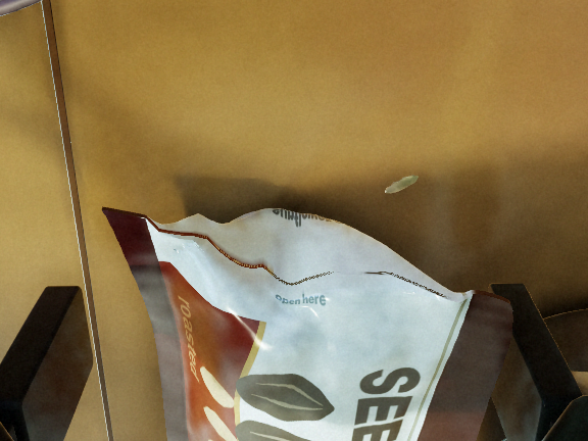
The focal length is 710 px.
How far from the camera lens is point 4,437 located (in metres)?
0.106

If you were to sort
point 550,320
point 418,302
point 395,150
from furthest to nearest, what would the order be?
point 550,320 → point 395,150 → point 418,302

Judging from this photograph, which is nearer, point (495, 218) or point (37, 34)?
point (37, 34)

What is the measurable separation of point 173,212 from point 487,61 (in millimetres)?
71

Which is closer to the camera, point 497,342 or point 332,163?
point 497,342

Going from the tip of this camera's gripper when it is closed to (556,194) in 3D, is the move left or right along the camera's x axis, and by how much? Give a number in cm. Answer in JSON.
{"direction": "right", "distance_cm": 5.7}

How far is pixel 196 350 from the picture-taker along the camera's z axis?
0.153 metres

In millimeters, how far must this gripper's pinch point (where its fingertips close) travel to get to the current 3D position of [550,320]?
64

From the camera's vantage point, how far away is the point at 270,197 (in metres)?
0.150

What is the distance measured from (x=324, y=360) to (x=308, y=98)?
0.049 metres

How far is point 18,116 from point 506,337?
0.099 meters

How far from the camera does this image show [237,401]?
14.4cm

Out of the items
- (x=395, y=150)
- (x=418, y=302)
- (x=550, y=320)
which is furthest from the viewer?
(x=550, y=320)

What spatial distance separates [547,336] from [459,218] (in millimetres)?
33

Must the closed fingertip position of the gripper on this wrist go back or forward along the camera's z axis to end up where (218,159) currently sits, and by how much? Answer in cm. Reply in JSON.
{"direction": "back", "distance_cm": 2.2}

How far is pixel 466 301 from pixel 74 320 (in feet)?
0.256

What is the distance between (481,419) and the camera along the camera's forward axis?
5.48 inches

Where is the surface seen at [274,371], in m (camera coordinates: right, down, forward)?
(-0.004, 0.028, 0.131)

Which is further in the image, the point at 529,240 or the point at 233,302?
the point at 529,240

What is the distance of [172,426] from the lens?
0.189 meters

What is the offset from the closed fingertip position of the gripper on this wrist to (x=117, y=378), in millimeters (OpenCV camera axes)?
(-46, 27, 29)

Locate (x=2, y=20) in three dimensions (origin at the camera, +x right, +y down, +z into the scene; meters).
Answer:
(-0.050, -0.035, 0.124)

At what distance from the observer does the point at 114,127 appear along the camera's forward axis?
13.8 centimetres

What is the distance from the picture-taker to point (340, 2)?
0.120m

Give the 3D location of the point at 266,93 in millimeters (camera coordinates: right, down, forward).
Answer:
(-5, -24, 133)

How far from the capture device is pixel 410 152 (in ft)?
0.464
